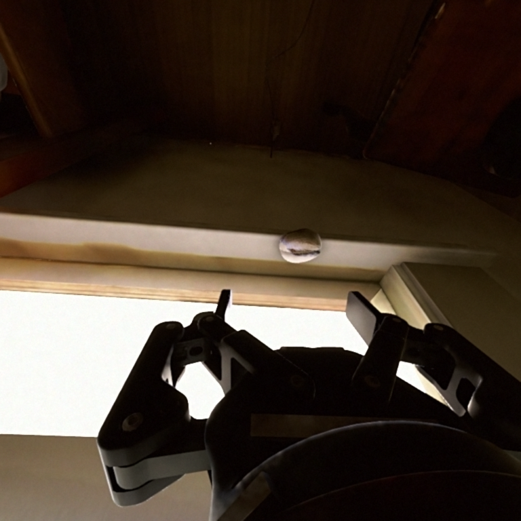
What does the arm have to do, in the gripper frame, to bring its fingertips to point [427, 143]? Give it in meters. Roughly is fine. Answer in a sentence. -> The fingertips will meet point [427, 143] after a gripper-frame move of 0.30 meters right, 0.16 meters up and 0.28 meters forward.
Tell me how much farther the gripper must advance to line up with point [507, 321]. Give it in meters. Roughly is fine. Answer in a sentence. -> The fingertips would draw level with point [507, 321] after a forward move of 0.08 meters.
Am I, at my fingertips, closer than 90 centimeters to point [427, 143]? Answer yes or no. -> Yes.
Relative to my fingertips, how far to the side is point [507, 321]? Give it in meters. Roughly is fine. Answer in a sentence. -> To line the gripper up with point [507, 321], it needs to move 0.29 meters right.
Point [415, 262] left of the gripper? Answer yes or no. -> No.
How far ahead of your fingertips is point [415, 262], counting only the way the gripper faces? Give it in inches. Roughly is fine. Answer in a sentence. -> Along the tool axis, point [415, 262] sits beyond the tool tip by 7 inches.
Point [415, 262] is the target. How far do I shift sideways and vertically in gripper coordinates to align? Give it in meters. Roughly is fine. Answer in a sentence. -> Aligning the claw with point [415, 262] in the gripper frame takes 0.24 meters right and 0.03 meters down.
